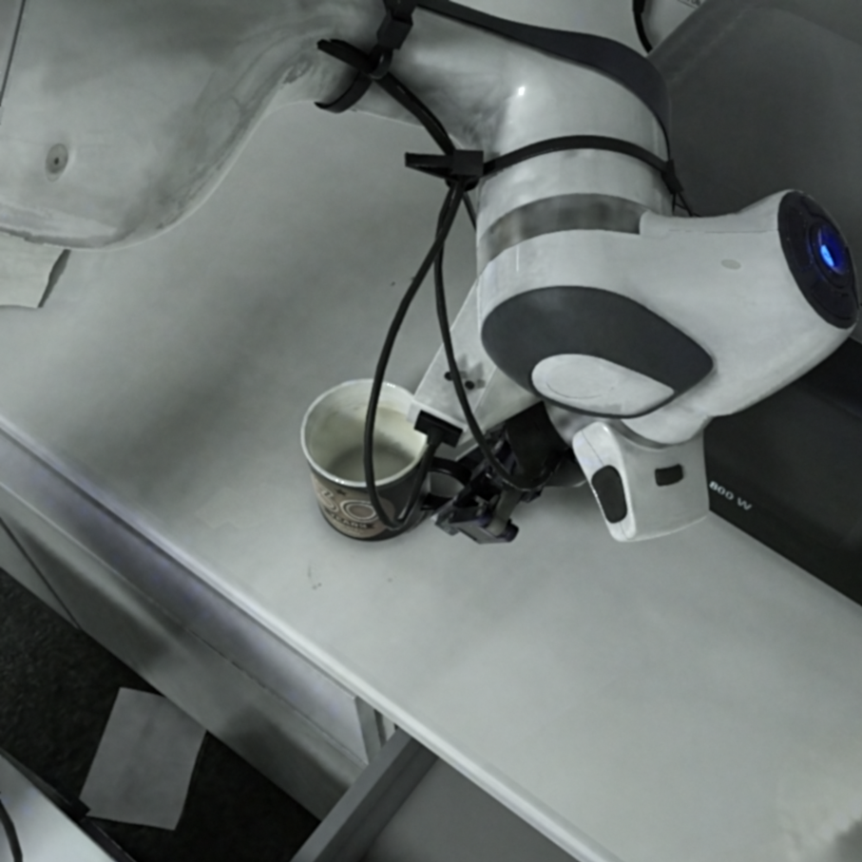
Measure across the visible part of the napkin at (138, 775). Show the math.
True size ≈ 19.1 cm
Endpoints: (125, 821), (163, 696)
Apparent size = sqrt((163 - 125)^2 + (821 - 696)^2) = 131 px
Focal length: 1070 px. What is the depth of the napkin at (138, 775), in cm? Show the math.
Depth = focal length * true size / apparent size = 1070 * 19.1 / 131 = 156.0 cm
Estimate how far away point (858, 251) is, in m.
0.631
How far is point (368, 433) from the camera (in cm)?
48.5
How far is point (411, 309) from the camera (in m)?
0.928
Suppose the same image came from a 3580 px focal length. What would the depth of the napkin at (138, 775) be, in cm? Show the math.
Depth = focal length * true size / apparent size = 3580 * 19.1 / 131 = 522.0 cm
